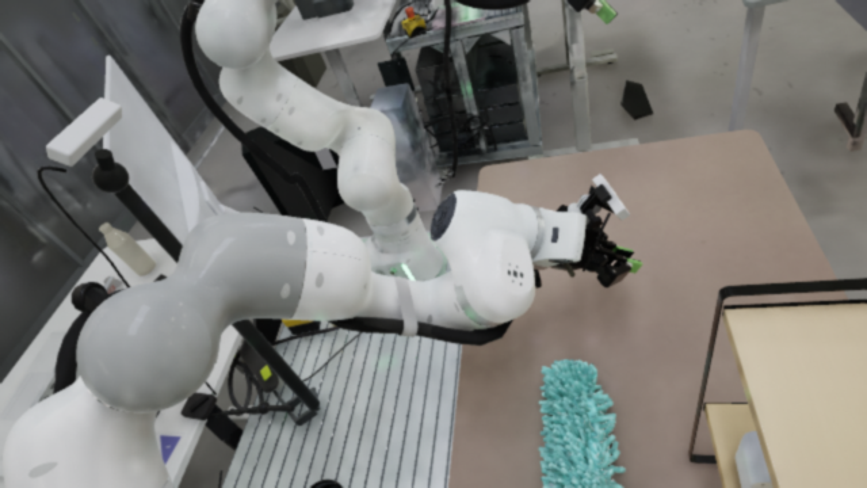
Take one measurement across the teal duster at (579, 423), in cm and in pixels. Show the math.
Real size ~ 9.5 cm
Opposite edges: (543, 423), (614, 423)
Size in pixels = 614 - 543 = 71 px
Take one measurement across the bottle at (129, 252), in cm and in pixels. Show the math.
Real size ~ 17.2 cm
Opposite edges: (102, 225), (150, 272)
Size in pixels = sqrt((150 - 102)**2 + (272 - 225)**2) = 67 px
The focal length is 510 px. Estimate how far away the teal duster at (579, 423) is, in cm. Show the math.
Distance from the camera = focal length * real size / size in pixels = 510 * 9.5 / 71 = 68.2 cm
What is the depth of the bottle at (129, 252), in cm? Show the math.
Distance from the camera = focal length * real size / size in pixels = 510 * 17.2 / 67 = 130.9 cm
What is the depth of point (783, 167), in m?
2.110
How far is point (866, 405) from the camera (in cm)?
36.4
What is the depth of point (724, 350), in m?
0.770
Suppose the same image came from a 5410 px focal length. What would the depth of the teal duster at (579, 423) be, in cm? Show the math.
Distance from the camera = focal length * real size / size in pixels = 5410 * 9.5 / 71 = 723.9 cm
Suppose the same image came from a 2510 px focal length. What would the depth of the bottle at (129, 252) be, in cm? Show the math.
Distance from the camera = focal length * real size / size in pixels = 2510 * 17.2 / 67 = 644.4 cm
